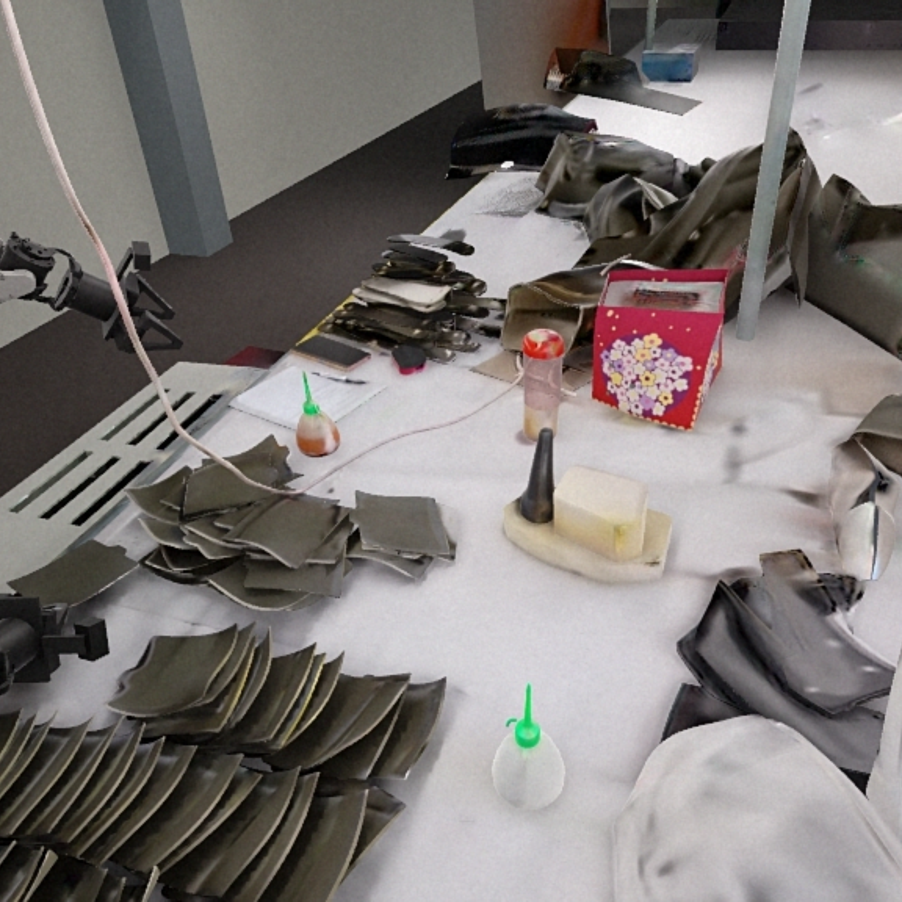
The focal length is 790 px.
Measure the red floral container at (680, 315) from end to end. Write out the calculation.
Physical span ≈ 28.3 cm
Opposite edges: (652, 420), (663, 269)
Span in pixels = √((663 − 652)² + (420 − 269)²) = 151 px
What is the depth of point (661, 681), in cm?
91.2
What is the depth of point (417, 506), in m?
1.153
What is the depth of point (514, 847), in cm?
75.5
